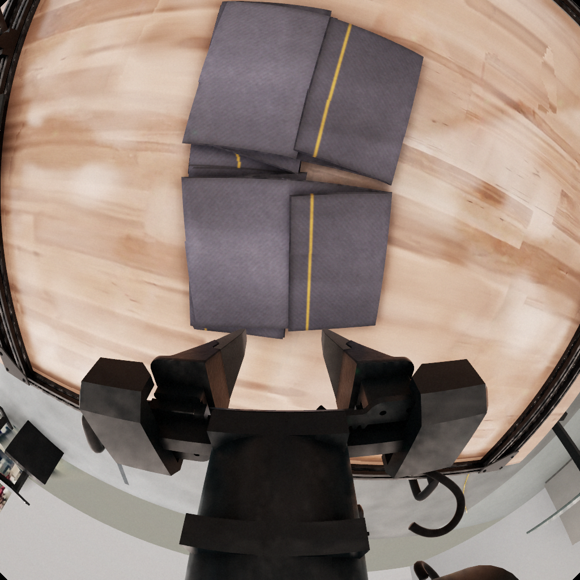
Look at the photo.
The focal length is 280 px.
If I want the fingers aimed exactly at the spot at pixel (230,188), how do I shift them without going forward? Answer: Left: 1.6 inches / up: 3.6 inches
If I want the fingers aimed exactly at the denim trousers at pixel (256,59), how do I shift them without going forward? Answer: Left: 0.8 inches / up: 7.7 inches
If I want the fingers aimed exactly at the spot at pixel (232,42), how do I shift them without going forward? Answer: Left: 1.6 inches / up: 8.4 inches
